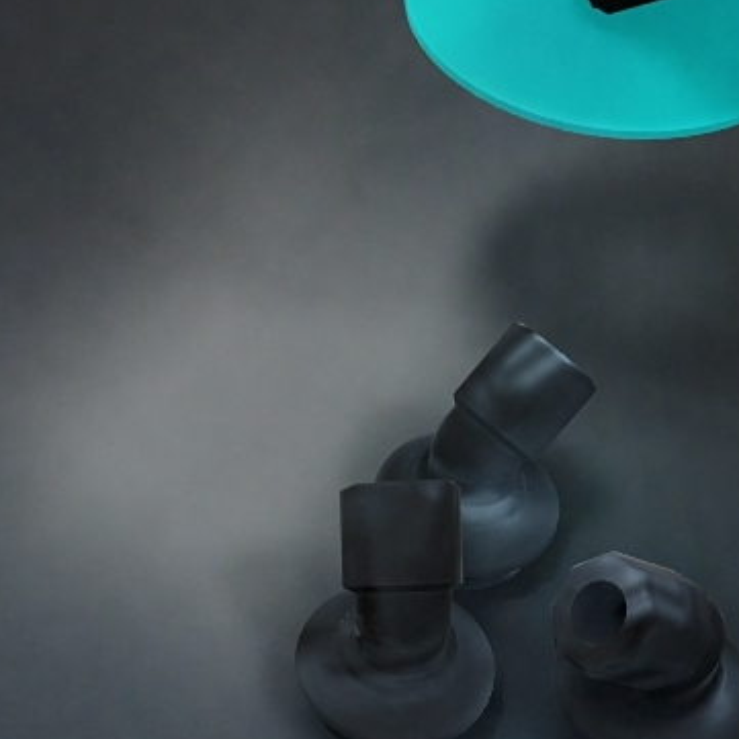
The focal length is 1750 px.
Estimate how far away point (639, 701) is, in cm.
25.2
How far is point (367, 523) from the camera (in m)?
0.25
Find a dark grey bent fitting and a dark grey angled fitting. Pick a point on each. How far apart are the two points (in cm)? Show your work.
Dark grey bent fitting: pixel (375, 654), depth ≈ 25.2 cm
Dark grey angled fitting: pixel (690, 711), depth ≈ 25.1 cm
Offset across the image ≈ 4.6 cm
Depth offset = 25.2 - 25.1 = 0.1 cm
Distance = √(offset across the image² + depth offset²) = √(4.6² + 0.1²) = 4.6 cm
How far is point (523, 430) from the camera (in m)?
0.26
